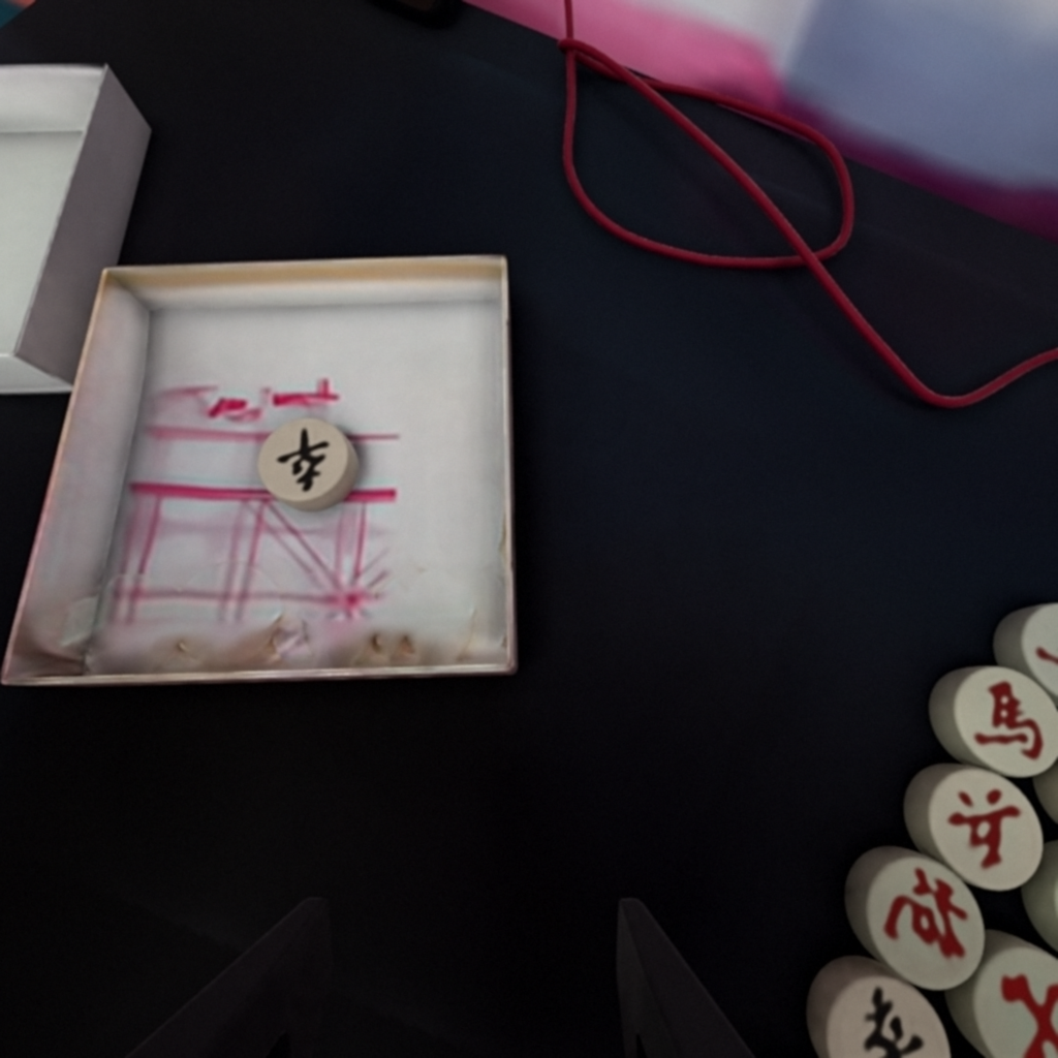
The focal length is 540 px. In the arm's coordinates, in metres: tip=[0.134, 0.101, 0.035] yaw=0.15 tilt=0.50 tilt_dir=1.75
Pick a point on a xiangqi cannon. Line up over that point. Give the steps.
Xiangqi cannon: at (894, 920)
Where the gripper would land: (499, 837)
Offset right in the picture ≈ 0.091 m
Offset up in the picture ≈ -0.014 m
Picture right, in the arm's axes = (cos(yaw), sin(yaw)) = (cos(0.15), sin(0.15)) = (0.989, 0.149)
Picture up, in the arm's axes = (-sin(yaw), cos(yaw)) = (-0.149, 0.989)
Move = offset right × picture right + offset up × picture up = 0.091 × (0.989, 0.149) + (-0.014) × (-0.149, 0.989) = (0.092, 0.000) m
New position = tip + move = (0.134, 0.101) + (0.092, 0.000) = (0.226, 0.101) m
Length of the move = √(0.092² + 0.000²) = 0.092 m
Already lined up (within 0.02 m)? 0.092 ≥ 0.02, so no
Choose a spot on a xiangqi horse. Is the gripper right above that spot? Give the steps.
Xiangqi horse: at (994, 724)
Where the gripper would land: (499, 837)
Offset right in the picture ≈ 0.124 m
Offset up in the picture ≈ 0.029 m
Picture right, in the arm's axes = (cos(yaw), sin(yaw)) = (cos(0.15), sin(0.15)) = (0.989, 0.149)
Picture up, in the arm's axes = (-sin(yaw), cos(yaw)) = (-0.149, 0.989)
Move = offset right × picture right + offset up × picture up = 0.124 × (0.989, 0.149) + 0.029 × (-0.149, 0.989) = (0.118, 0.047) m
New position = tip + move = (0.134, 0.101) + (0.118, 0.047) = (0.252, 0.148) m
Length of the move = √(0.118² + 0.047²) = 0.127 m
Lined up (within 0.02 m)? 0.127 ≥ 0.02, so no
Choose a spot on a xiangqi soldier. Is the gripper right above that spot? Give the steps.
Xiangqi soldier: at (998, 837)
Where the gripper would land: (499, 837)
Offset right in the picture ≈ 0.119 m
Offset up in the picture ≈ 0.003 m
Picture right, in the arm's axes = (cos(yaw), sin(yaw)) = (cos(0.15), sin(0.15)) = (0.989, 0.149)
Picture up, in the arm's axes = (-sin(yaw), cos(yaw)) = (-0.149, 0.989)
Move = offset right × picture right + offset up × picture up = 0.119 × (0.989, 0.149) + 0.003 × (-0.149, 0.989) = (0.117, 0.021) m
New position = tip + move = (0.134, 0.101) + (0.117, 0.021) = (0.251, 0.122) m
Length of the move = √(0.117² + 0.021²) = 0.119 m
Lined up (within 0.02 m)? 0.119 ≥ 0.02, so no
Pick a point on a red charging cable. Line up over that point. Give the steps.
Red charging cable: at (612, 67)
Where the gripper would land: (499, 837)
Offset right in the picture ≈ 0.037 m
Offset up in the picture ≈ 0.251 m
Picture right, in the arm's axes = (cos(yaw), sin(yaw)) = (cos(0.15), sin(0.15)) = (0.989, 0.149)
Picture up, in the arm's axes = (-sin(yaw), cos(yaw)) = (-0.149, 0.989)
Move = offset right × picture right + offset up × picture up = 0.037 × (0.989, 0.149) + 0.251 × (-0.149, 0.989) = (-0.001, 0.254) m
New position = tip + move = (0.134, 0.101) + (-0.001, 0.254) = (0.133, 0.355) m
Length of the move = √((-0.001)² + 0.254²) = 0.254 m
Already lined up (within 0.02 m)? 0.254 ≥ 0.02, so no
